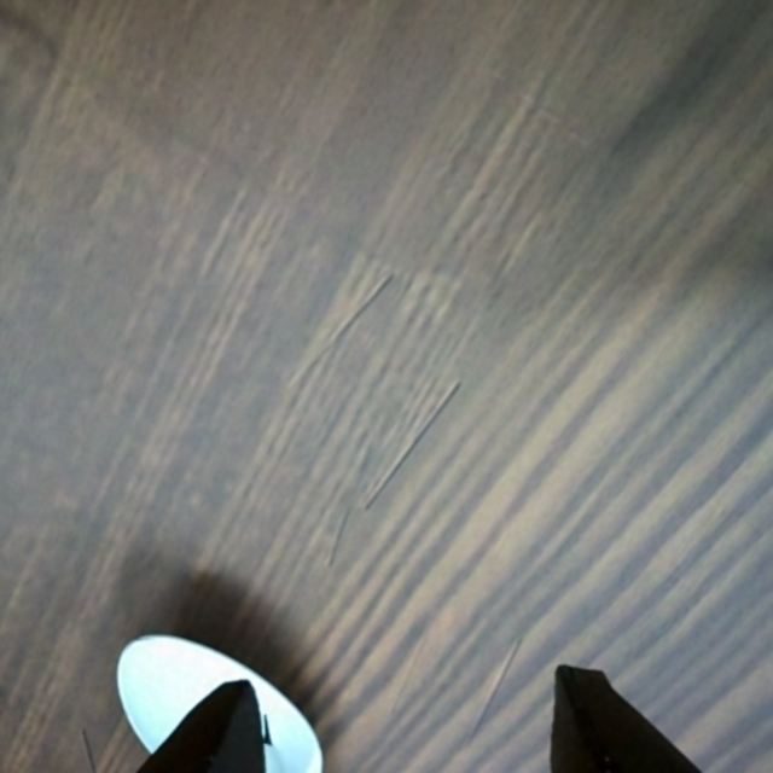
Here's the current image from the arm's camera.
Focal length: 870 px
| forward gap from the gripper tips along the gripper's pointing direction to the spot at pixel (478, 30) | 96 millimetres |
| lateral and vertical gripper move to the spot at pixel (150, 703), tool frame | 56 millimetres to the left, 75 millimetres down |
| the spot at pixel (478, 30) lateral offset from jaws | 15 millimetres to the right |
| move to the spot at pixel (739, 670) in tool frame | 79 millimetres to the right, 68 millimetres down, 83 millimetres forward |
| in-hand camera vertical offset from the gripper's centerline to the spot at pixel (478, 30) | 67 millimetres up |
